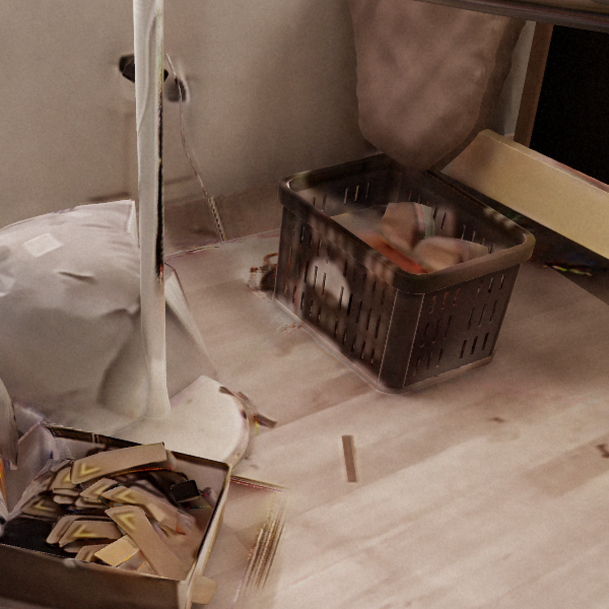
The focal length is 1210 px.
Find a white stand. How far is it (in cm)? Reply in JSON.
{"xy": [208, 424], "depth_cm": 204.0}
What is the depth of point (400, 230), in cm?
230.3
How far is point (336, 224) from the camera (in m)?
2.236
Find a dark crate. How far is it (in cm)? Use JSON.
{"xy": [393, 357], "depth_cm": 221.0}
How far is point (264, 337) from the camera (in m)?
2.360
